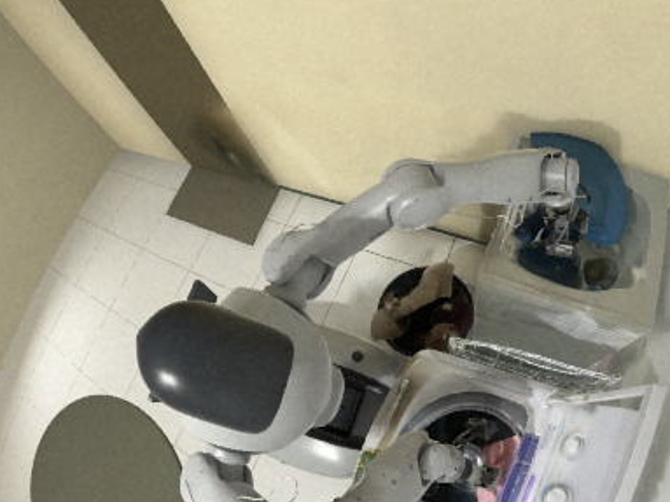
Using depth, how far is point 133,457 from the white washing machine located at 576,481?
About 1.68 metres.
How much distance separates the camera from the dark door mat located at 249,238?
2.57 metres, roughly.
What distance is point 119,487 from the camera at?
Around 1.59 metres.
